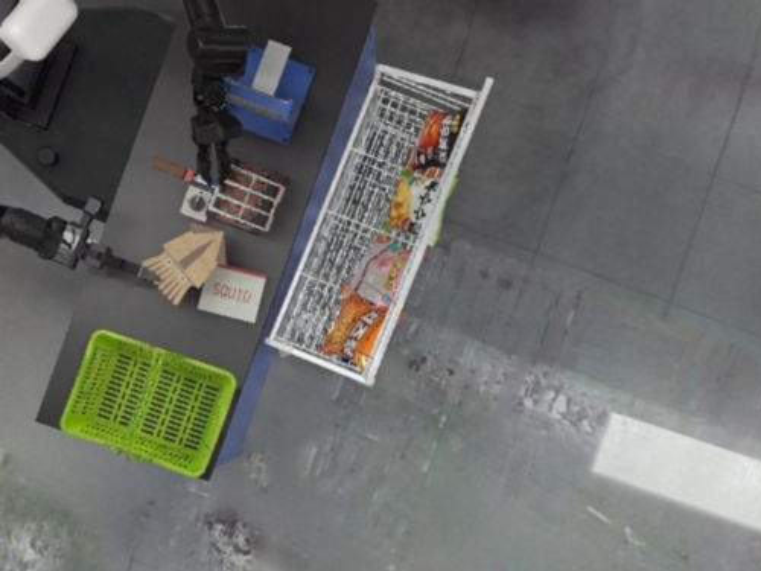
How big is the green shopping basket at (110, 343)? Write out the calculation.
True size: about 34.8 cm
Edge pixels: (76, 379), (220, 431)
Apparent size = sqrt((220 - 76)^2 + (431 - 379)^2) = 153 px
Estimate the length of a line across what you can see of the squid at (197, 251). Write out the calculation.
True size: about 19.4 cm
Edge pixels: (156, 284), (223, 232)
Apparent size = sqrt((223 - 156)^2 + (284 - 232)^2) = 85 px
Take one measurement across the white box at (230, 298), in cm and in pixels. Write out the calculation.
True size: about 11.8 cm
Edge pixels: (226, 316), (238, 268)
Apparent size = sqrt((238 - 226)^2 + (316 - 268)^2) = 49 px
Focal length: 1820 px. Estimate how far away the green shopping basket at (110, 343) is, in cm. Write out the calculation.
Distance = focal length * true size / apparent size = 1820 * 34.8 / 153 = 414.0 cm
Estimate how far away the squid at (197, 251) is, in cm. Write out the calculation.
Distance = focal length * true size / apparent size = 1820 * 19.4 / 85 = 415.4 cm
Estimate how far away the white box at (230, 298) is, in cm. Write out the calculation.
Distance = focal length * true size / apparent size = 1820 * 11.8 / 49 = 438.3 cm
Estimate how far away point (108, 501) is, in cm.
523.1
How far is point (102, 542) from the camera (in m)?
5.230
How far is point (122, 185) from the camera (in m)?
4.346
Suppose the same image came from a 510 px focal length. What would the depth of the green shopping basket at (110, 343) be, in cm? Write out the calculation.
Distance = focal length * true size / apparent size = 510 * 34.8 / 153 = 116.0 cm
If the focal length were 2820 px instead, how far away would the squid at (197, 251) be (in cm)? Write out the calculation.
Distance = focal length * true size / apparent size = 2820 * 19.4 / 85 = 643.6 cm
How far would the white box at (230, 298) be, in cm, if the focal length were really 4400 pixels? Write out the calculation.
Distance = focal length * true size / apparent size = 4400 * 11.8 / 49 = 1059.6 cm
